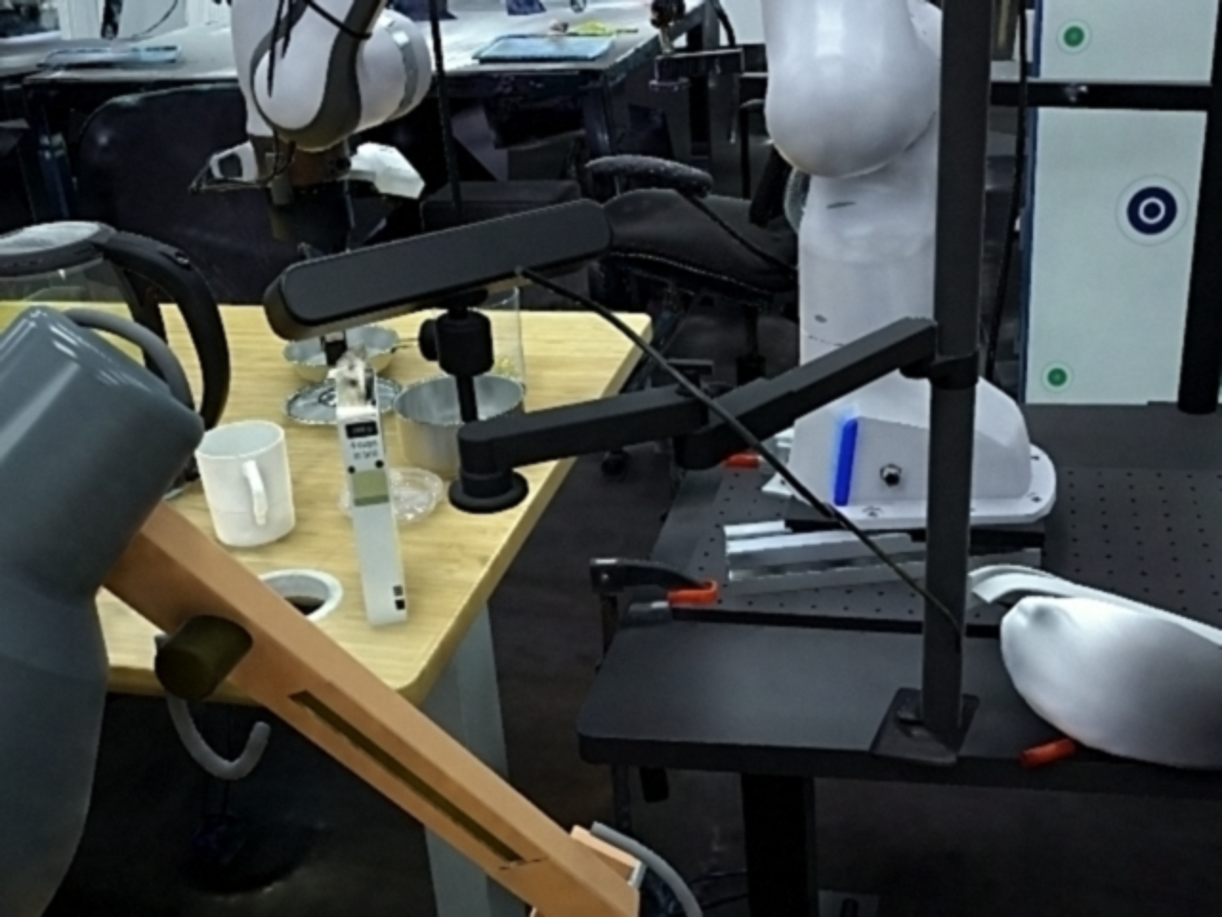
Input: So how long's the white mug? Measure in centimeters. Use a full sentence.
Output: Along its longest axis, the white mug measures 11 centimeters.
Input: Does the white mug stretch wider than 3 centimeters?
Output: yep
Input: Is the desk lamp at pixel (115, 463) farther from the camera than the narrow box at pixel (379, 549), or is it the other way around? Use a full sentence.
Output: Comparing the narrow box at pixel (379, 549) and the desk lamp at pixel (115, 463), the more distant object is the narrow box.
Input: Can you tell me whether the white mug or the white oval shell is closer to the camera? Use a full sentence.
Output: Checking the white mug against the white oval shell, the one with less depth is the white oval shell.
